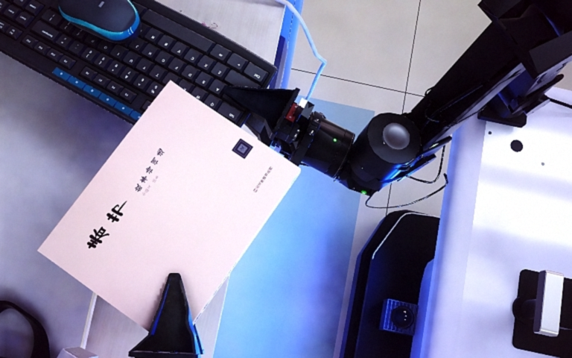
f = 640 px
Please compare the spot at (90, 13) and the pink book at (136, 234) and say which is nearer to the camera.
The pink book at (136, 234)
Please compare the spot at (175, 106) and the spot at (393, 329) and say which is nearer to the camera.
The spot at (175, 106)
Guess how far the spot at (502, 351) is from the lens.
875mm
